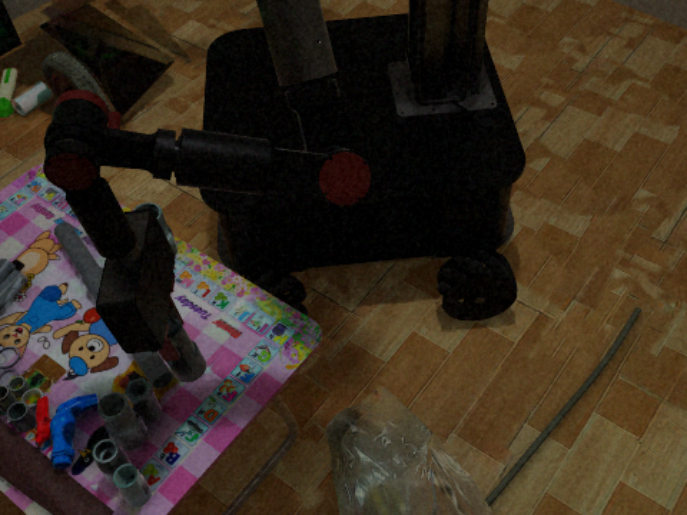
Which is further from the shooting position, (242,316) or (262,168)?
(242,316)

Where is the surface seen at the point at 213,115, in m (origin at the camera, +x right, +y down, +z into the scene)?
(-0.253, -0.279, 1.463)

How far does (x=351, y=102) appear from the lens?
1.464 metres

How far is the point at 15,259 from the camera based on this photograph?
4.037 feet

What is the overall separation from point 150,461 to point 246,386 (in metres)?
0.160

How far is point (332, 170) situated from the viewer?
2.641ft

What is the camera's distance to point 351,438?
3.750 ft

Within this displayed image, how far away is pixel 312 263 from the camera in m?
1.433

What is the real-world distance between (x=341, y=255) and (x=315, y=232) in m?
0.080

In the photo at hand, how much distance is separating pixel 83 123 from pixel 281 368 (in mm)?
479

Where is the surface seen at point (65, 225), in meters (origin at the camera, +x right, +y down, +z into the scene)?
(-0.456, -0.053, 1.227)

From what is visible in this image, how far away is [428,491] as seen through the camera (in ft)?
3.589

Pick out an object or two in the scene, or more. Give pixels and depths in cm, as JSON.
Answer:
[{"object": "long brown curved strip", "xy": [40, 482], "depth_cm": 97.5}]

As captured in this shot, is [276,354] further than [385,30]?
No

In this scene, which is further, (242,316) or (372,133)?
(372,133)

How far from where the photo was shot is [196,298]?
1.158 meters

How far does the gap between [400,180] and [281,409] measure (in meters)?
0.447

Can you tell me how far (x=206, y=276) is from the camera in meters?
1.184
